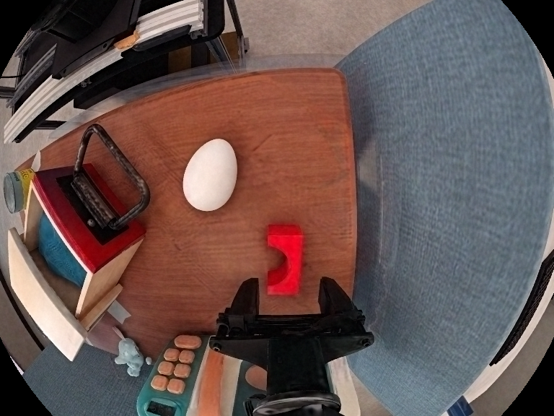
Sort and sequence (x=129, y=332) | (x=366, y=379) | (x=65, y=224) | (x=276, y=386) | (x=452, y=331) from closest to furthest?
(x=276, y=386) → (x=65, y=224) → (x=452, y=331) → (x=129, y=332) → (x=366, y=379)

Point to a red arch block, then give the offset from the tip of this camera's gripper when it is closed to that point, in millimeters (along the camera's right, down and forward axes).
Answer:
(278,282), offset (-9, -1, 13)

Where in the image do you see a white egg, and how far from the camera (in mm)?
[205, 166], 141 mm

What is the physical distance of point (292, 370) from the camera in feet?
0.26

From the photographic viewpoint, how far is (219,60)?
11.31 inches

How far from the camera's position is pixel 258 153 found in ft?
0.59

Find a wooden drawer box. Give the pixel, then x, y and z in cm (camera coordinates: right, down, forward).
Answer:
[74,328], at (-19.9, 11.8, 11.3)

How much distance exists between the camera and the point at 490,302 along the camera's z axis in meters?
0.10

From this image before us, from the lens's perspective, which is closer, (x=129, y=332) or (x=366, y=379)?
(x=129, y=332)

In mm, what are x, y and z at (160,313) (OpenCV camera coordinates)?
(-153, 139, 223)

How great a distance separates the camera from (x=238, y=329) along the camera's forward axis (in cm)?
11.5

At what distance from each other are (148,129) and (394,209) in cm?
27.7

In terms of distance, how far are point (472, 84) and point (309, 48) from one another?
0.85 meters

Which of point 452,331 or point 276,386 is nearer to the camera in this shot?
point 276,386

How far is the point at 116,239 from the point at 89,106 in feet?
1.64

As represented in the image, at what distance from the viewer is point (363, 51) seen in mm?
192

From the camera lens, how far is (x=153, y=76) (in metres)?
0.47

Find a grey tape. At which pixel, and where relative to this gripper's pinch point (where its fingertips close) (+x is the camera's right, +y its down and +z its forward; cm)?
(114, 306), offset (-24.9, 7.8, 5.3)

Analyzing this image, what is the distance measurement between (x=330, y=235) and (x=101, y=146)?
0.27m

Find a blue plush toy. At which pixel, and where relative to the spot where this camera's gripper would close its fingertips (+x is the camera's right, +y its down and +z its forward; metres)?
(125, 349), offset (-0.244, 0.151, 0.047)

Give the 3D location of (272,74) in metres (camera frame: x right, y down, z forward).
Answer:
(-0.004, -0.118, 0.161)

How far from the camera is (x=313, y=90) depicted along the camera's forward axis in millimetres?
165
